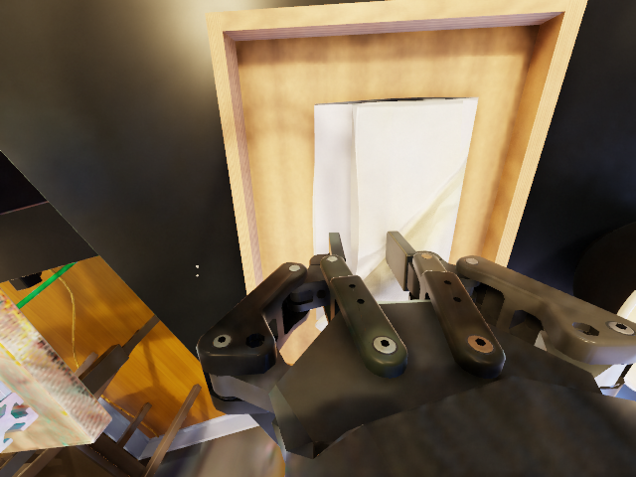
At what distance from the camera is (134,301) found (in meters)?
1.234

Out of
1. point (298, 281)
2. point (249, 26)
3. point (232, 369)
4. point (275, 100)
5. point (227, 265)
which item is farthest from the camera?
point (227, 265)

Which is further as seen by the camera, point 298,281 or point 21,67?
point 21,67

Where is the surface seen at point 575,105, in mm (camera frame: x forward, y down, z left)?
(153, -78, -152)

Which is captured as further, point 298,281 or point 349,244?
point 349,244

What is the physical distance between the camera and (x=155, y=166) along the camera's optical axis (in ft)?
0.634

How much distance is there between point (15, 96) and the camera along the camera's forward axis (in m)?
0.183

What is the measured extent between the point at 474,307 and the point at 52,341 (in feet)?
6.767

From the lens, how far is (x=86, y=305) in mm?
1275

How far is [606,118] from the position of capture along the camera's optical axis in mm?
154

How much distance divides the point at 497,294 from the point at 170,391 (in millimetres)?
1842

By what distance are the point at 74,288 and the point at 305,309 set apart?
1624 millimetres

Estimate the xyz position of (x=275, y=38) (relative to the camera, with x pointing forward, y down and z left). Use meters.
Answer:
(0.147, -0.114, 0.024)

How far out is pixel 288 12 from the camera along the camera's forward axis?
12.9 cm

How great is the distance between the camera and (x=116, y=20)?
159 mm

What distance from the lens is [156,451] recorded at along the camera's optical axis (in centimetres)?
113.2

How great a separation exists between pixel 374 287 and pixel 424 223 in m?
0.058
